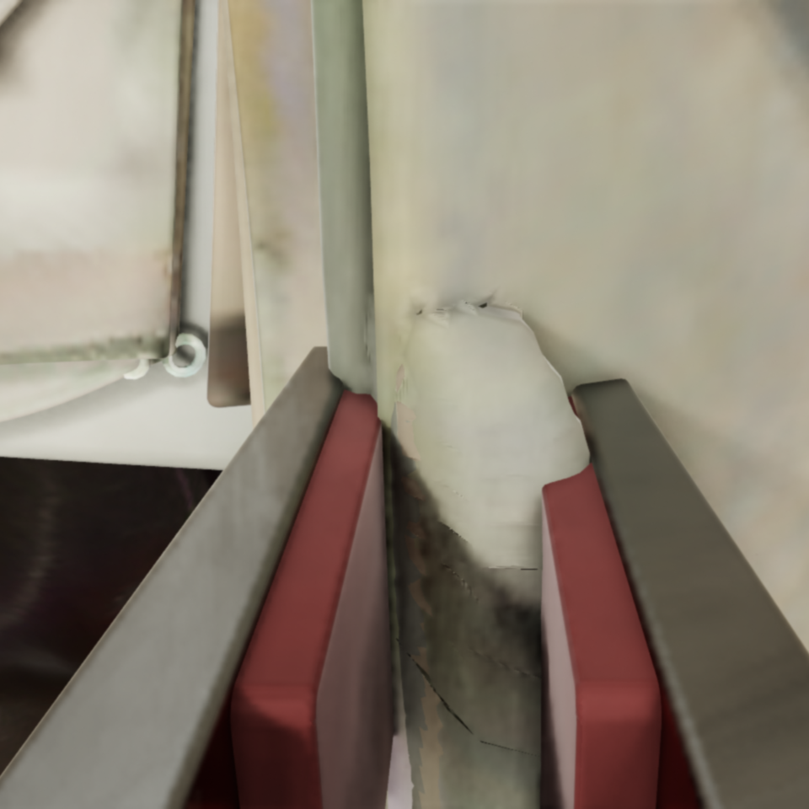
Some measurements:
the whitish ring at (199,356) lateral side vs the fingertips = left
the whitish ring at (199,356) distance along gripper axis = 20.1 centimetres
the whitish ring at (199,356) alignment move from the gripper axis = left by 7.8 centimetres, down by 5.0 centimetres
